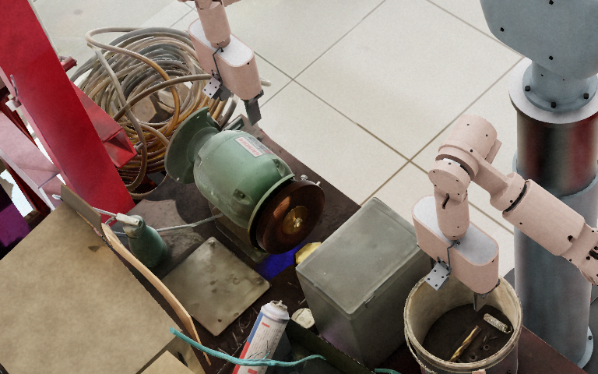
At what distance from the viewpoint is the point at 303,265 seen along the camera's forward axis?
1.879 m

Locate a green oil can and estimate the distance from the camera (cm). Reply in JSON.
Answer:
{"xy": [153, 252], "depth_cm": 218.5}

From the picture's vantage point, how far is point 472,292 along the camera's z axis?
1929 millimetres

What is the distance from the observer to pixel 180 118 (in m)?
2.867

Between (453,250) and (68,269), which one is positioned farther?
(68,269)

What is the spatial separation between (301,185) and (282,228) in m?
0.092

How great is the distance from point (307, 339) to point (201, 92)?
1.129 metres

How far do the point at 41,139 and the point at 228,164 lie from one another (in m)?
0.398

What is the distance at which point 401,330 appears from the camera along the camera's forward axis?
198.4 centimetres

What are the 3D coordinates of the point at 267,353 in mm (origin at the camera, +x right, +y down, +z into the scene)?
(-56, 297, 1953)

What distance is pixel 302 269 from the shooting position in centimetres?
187.4

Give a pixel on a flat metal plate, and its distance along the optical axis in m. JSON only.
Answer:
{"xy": [225, 278], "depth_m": 2.161}

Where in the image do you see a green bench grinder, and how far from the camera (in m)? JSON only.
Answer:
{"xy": [278, 204], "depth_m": 2.001}

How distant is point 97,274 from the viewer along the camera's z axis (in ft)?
6.343

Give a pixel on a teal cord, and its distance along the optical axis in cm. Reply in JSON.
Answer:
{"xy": [268, 363], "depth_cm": 187.3}

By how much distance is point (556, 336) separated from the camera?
260.2 cm

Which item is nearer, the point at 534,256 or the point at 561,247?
the point at 561,247

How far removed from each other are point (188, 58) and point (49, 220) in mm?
1064

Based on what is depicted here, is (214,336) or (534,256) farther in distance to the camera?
(534,256)

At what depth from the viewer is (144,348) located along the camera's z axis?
1.828 m

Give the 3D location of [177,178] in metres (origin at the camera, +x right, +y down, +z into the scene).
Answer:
(-0.245, -0.017, 2.211)
